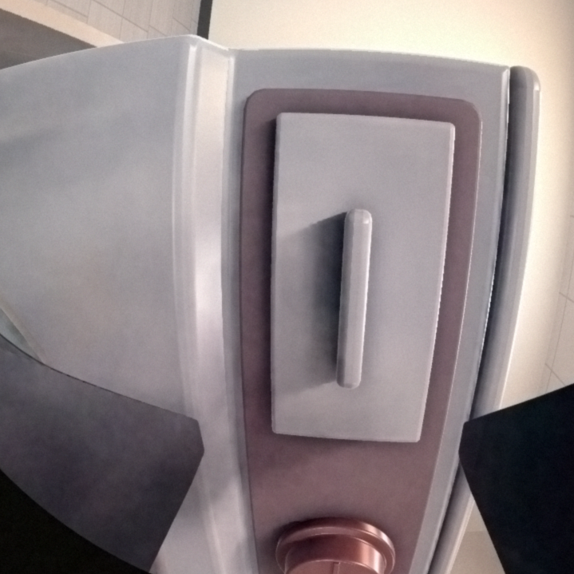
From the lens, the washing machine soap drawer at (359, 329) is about 10.9 cm away.
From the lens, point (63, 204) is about 10.6 cm away.
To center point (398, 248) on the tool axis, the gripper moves 1.9 cm to the right and 4.6 cm up.
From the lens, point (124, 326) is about 11.3 cm away.
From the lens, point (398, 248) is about 11.5 cm away.
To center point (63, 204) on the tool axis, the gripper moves 8.1 cm to the left and 6.2 cm up.
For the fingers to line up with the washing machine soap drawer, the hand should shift 0.8 cm to the right.
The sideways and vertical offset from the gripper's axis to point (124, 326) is 6.2 cm to the left and 2.4 cm up.
